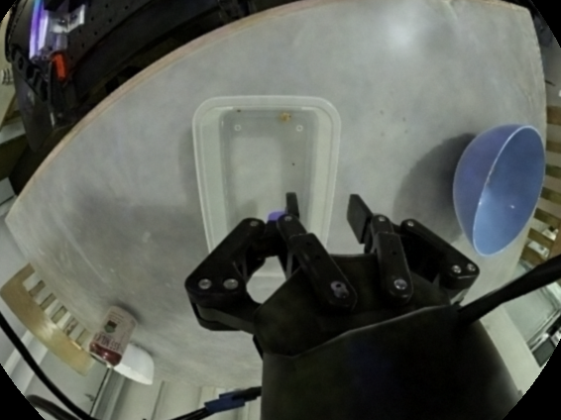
From the fingertips, the distance to point (474, 147) comes to 0.167 m.
Point (363, 73) sits 0.122 m from the gripper's fingertips.
To line the gripper up with point (146, 137) in its own frame, it must move 0.048 m up.
The side offset from the fingertips to point (146, 137) works out to 0.168 m to the left.
Point (146, 137) lies ahead of the gripper tips, along the gripper axis, by 0.046 m.
